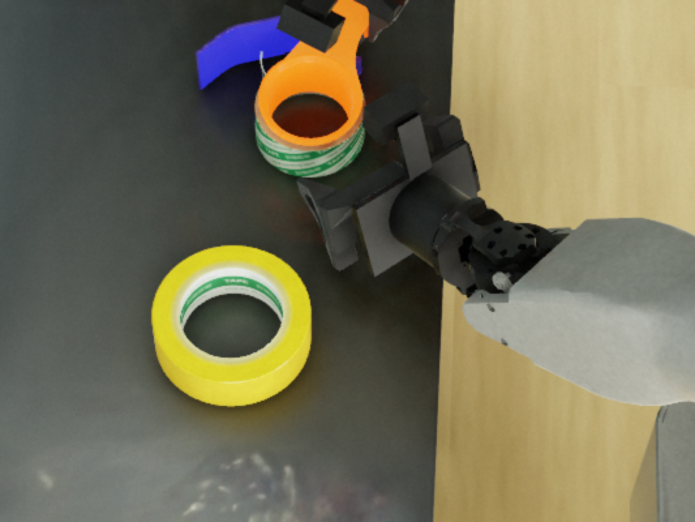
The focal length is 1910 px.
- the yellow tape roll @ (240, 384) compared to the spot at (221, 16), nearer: the yellow tape roll @ (240, 384)
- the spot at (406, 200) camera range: 1.40 m
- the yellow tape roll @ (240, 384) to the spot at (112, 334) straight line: 0.12 m
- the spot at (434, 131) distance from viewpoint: 1.45 m
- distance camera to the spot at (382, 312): 1.46 m
